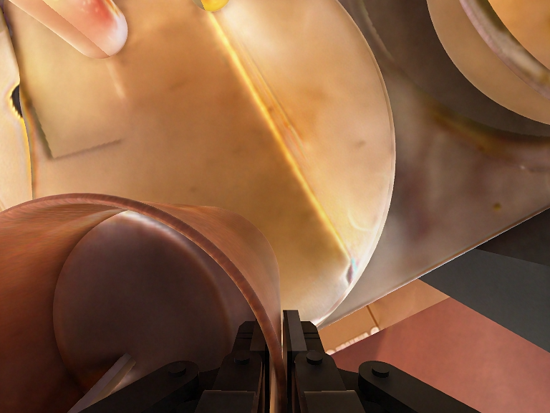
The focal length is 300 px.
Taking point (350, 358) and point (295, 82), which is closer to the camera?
point (295, 82)

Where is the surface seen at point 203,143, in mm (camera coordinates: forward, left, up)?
(320, 77, 67)

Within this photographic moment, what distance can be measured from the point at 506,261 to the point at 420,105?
8.34 inches

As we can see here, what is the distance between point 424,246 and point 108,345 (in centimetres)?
34.0

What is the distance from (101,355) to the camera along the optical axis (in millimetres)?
150

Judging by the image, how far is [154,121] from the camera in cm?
32.1

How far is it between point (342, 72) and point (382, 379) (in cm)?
30.3

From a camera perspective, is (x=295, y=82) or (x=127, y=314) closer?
(x=127, y=314)

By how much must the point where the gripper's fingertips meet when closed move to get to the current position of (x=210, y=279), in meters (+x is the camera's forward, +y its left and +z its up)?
(0.014, 0.032, 0.022)

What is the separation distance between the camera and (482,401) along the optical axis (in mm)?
1152

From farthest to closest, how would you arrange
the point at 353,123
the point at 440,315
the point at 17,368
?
1. the point at 440,315
2. the point at 353,123
3. the point at 17,368

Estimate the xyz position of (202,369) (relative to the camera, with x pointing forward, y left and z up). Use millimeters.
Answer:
(146, 36, -80)

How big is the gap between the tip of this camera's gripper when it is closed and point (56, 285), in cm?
11.4

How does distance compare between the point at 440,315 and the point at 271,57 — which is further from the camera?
the point at 440,315

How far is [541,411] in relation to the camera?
1.146 m

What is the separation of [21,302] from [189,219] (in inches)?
3.74

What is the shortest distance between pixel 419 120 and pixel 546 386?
1412 mm

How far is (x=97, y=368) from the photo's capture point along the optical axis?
0.495 feet

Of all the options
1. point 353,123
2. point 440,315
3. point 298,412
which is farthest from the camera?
point 440,315

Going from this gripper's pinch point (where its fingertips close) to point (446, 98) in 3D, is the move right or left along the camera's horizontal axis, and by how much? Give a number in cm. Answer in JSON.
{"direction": "right", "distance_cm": 20.5}

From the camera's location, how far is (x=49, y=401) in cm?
13.8

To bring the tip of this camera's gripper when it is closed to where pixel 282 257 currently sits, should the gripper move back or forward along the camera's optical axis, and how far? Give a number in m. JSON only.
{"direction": "forward", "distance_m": 0.191}

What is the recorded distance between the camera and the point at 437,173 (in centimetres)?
36.0

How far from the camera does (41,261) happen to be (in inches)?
5.26

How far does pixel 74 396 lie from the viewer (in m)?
0.148

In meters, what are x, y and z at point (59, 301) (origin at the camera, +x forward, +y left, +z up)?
(0.151, 0.109, -0.048)

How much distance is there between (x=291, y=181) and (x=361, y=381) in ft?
0.808
